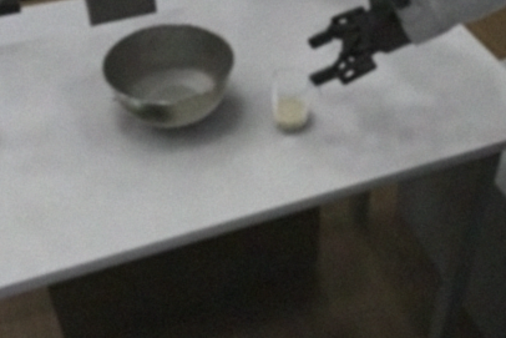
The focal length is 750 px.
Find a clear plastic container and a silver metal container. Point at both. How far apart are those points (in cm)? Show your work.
Clear plastic container: at (289, 110), depth ≈ 120.0 cm
Silver metal container: at (158, 85), depth ≈ 132.4 cm
Difference in the image plane ≈ 23.1 cm
Depth difference = 132.4 - 120.0 = 12.4 cm
Total distance = √(difference in the image plane² + depth difference²) = √(23.1² + 12.4²) = 26.2 cm
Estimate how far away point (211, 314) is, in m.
1.818
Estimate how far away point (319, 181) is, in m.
1.143
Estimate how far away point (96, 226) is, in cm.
108.2
